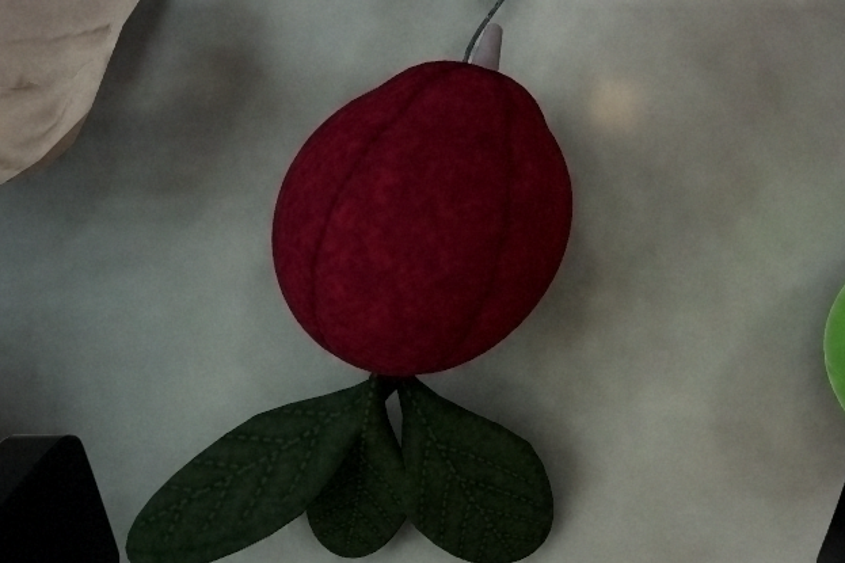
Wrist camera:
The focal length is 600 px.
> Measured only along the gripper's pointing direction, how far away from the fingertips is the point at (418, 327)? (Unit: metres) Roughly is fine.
About 0.04 m.
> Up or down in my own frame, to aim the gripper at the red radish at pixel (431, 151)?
Up.
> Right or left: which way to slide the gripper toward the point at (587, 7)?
Right.
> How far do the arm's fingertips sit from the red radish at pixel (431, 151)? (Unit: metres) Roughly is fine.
About 0.06 m.
